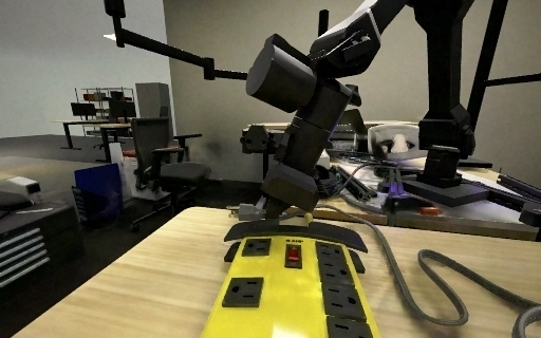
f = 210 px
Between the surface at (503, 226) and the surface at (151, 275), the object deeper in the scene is the surface at (503, 226).
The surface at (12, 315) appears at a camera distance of 41.0 inches.
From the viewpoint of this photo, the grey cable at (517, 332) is 4.6 inches away.
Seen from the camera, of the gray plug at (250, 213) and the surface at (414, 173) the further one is the surface at (414, 173).
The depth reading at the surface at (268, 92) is 8.6 inches.
